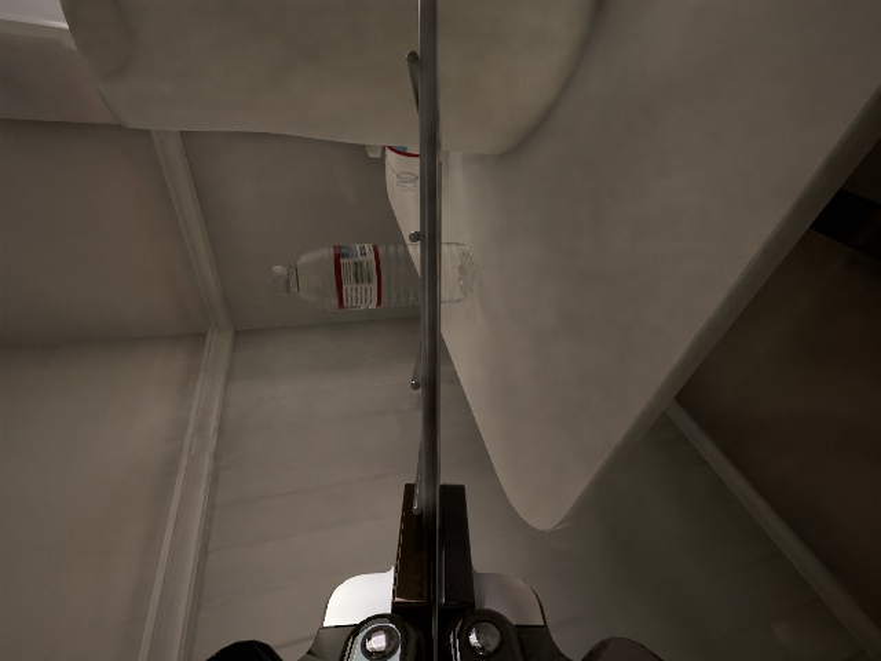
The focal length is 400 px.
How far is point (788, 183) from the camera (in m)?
0.133
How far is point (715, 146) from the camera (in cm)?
15.5
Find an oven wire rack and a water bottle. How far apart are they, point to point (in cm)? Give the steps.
Oven wire rack: pixel (426, 76), depth ≈ 6.4 cm
Water bottle: pixel (332, 270), depth ≈ 36.3 cm
Difference in the image plane ≈ 9.7 cm
Depth difference = 36.3 - 6.4 = 29.9 cm
Distance = sqrt(difference in the image plane^2 + depth difference^2) = sqrt(9.7^2 + 29.9^2) = 31.4 cm
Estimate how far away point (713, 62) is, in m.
0.153
